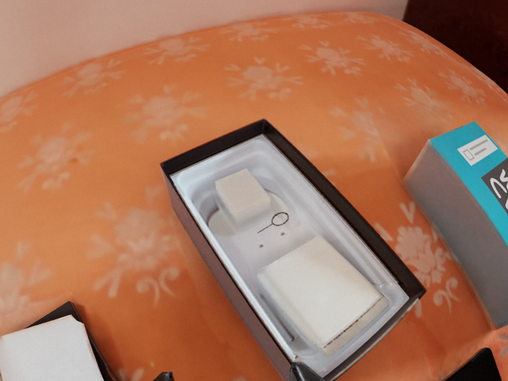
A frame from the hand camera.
- What gripper opening do I need for the small cream block near (241, 200)?
A: 3.1 cm
B: 6.8 cm
- A
- What is the Euclidean distance between the small cream block near (241, 200) and the cream rectangular block near (334, 315)?
A: 10.1 cm
B: 20.5 cm
- A
- Could you figure out which of the cream rectangular block near (334, 315) and the small cream block near (241, 200) is farther away?
A: the cream rectangular block
B: the small cream block
- B
